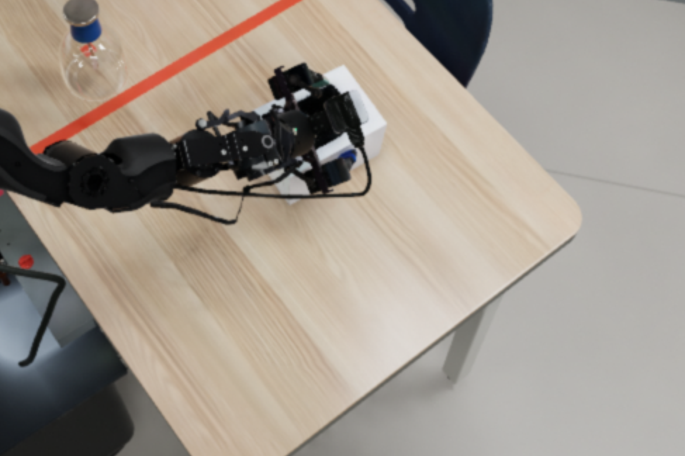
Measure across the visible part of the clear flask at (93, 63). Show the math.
Physical size: about 9.2 cm
Edges: (60, 71), (127, 56)
Size in the image = sqrt((127 - 60)^2 + (71 - 56)^2) = 69 px
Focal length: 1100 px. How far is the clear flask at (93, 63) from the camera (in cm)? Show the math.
Distance from the camera = focal length * physical size / size in the image = 1100 * 9.2 / 69 = 146.7 cm
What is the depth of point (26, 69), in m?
1.57
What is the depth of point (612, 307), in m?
2.18
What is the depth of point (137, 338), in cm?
137.4
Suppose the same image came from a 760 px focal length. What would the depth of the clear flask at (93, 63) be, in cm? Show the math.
Distance from the camera = focal length * physical size / size in the image = 760 * 9.2 / 69 = 101.3 cm
